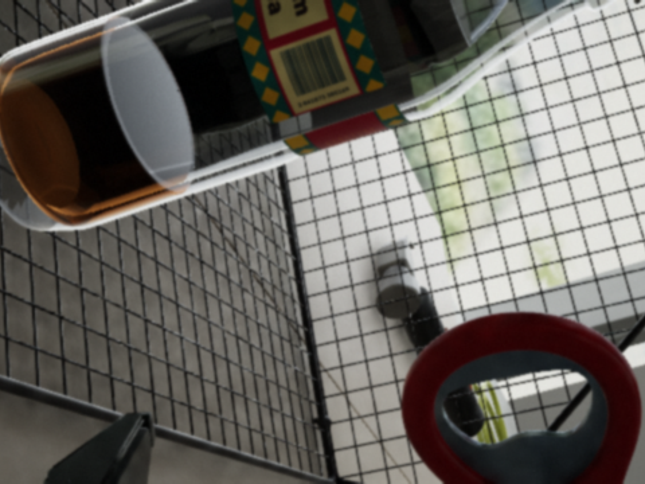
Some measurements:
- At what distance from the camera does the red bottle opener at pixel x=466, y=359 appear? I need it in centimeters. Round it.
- Looks like 19 centimeters.
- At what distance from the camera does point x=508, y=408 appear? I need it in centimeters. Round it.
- Looks like 132 centimeters.
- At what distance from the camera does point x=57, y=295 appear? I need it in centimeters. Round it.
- Looks like 30 centimeters.
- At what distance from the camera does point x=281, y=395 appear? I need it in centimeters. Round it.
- Looks like 46 centimeters.
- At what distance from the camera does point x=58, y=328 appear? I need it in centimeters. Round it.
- Looks like 30 centimeters.
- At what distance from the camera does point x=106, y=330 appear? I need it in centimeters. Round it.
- Looks like 32 centimeters.
